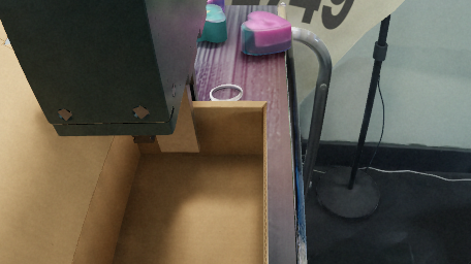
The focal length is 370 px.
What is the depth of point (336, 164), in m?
1.697
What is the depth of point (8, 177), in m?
0.135
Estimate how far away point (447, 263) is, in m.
1.346
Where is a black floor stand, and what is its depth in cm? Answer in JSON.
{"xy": [363, 196], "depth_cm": 156.0}
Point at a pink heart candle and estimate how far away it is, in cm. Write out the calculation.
Position in the image: (260, 35)
Edge pixels: (240, 33), (291, 33)
Size in pixels = 291 - 240 = 51 px
True size ~ 4.5 cm
Depth = focal length * true size / size in pixels = 370 * 4.5 / 51 = 32.6 cm
